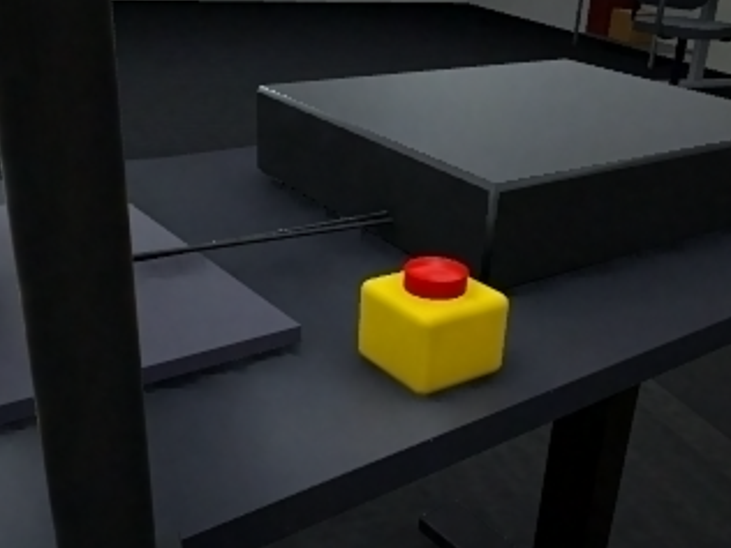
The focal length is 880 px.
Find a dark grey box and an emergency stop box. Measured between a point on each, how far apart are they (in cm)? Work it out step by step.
Dark grey box: pixel (431, 142), depth ≈ 73.0 cm
Emergency stop box: pixel (429, 322), depth ≈ 51.2 cm
Offset across the image ≈ 15.1 cm
Depth offset = 73.0 − 51.2 = 21.8 cm
Total distance = √(offset across the image² + depth offset²) = √(15.1² + 21.8²) = 26.5 cm
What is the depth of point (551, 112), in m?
0.852
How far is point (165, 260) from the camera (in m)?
0.669
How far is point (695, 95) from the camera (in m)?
0.960
